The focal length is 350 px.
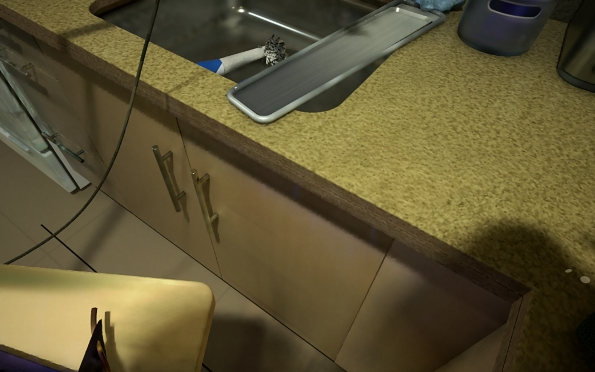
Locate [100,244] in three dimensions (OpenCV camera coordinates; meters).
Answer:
(-0.729, 0.216, 1.300)

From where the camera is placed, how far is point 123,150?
0.867 metres

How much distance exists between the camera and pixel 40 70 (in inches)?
33.41

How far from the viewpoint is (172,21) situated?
0.837 m

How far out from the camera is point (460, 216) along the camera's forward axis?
1.255 ft

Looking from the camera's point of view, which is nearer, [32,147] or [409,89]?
[409,89]

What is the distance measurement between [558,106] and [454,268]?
0.329 metres

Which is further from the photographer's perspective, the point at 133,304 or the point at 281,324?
the point at 281,324

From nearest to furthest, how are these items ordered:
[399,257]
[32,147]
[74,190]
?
[399,257]
[32,147]
[74,190]

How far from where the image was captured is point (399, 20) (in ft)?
2.193

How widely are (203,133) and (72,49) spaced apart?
0.267 m

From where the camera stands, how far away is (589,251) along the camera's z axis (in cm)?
36.1

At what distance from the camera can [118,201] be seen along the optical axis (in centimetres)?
124.3

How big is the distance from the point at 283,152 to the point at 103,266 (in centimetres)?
110.2

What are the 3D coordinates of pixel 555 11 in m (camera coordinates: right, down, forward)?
(0.507, -0.344, 0.692)

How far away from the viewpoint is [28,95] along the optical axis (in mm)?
1049

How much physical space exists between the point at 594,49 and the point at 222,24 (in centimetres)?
80.4
